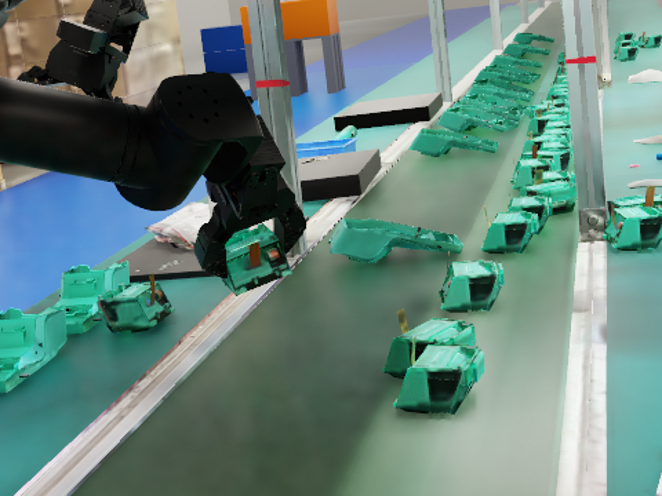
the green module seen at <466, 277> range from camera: 1.49 m
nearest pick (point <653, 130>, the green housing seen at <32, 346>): The green housing seen at <32, 346>
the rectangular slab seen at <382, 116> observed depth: 3.28 m
